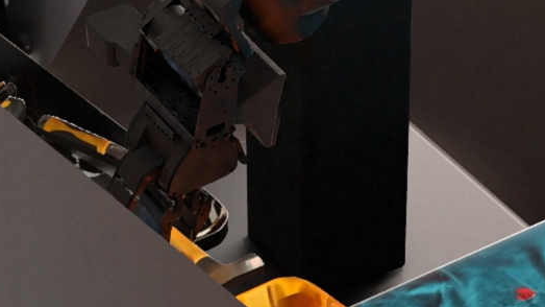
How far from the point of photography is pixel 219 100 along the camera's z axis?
72.80 inches

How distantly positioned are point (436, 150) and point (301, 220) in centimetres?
38.4

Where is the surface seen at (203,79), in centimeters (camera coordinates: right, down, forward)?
(-5.7, -6.1, 182.4)

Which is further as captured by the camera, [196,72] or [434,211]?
[434,211]

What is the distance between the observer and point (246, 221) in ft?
9.015

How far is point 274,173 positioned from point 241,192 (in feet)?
0.712

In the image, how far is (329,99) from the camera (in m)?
2.479

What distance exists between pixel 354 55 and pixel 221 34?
65.0 centimetres

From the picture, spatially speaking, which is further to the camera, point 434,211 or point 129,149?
point 434,211

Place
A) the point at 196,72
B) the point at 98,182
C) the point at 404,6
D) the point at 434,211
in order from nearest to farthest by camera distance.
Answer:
the point at 196,72, the point at 98,182, the point at 404,6, the point at 434,211

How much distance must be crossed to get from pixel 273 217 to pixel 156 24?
802 millimetres

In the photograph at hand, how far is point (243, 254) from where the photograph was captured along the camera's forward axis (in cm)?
268.7

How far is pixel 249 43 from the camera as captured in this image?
1.917 metres

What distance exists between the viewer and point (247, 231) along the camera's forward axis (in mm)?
2730

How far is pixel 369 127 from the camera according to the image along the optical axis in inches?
99.53

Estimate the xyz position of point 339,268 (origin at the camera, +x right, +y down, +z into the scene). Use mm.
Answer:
(80, 138, 2611)

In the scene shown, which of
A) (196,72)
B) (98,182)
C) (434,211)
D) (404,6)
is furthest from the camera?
(434,211)

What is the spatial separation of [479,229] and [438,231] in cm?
5.3

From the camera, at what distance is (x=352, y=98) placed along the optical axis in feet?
8.185

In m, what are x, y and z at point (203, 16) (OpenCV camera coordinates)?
(-0.058, -0.115, 1.839)

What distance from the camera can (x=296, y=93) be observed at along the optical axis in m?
2.479

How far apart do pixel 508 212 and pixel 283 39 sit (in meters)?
0.952

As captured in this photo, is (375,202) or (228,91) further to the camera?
(375,202)
